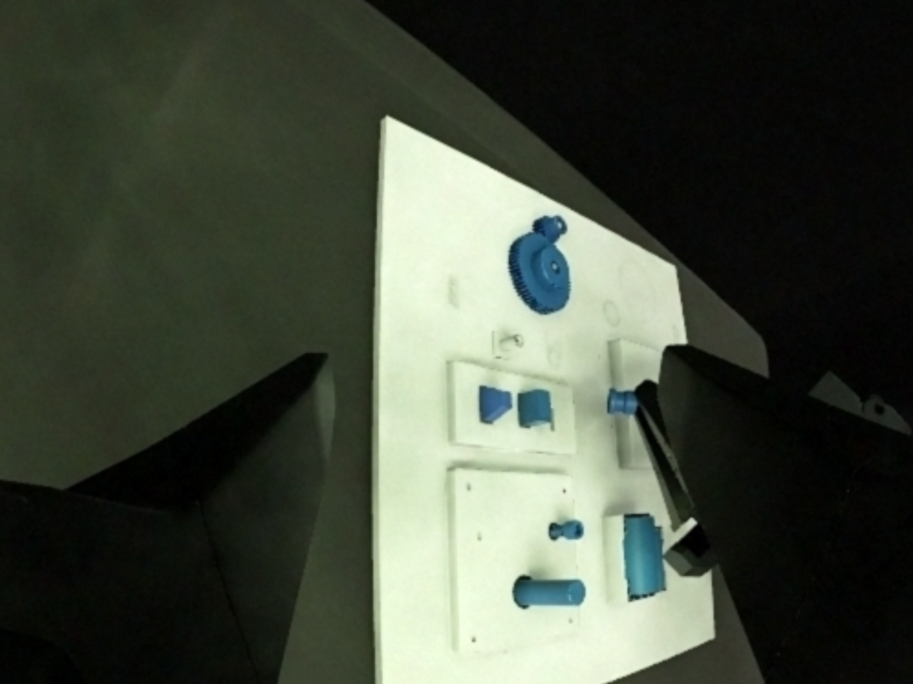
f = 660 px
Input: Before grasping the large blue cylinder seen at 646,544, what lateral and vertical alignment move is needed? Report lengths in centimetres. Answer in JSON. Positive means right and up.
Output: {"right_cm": 13.4, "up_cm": -28.2}
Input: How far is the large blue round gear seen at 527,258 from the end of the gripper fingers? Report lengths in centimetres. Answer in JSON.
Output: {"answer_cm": 36.9}
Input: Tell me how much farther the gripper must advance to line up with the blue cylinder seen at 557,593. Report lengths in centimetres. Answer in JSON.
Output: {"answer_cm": 16.1}
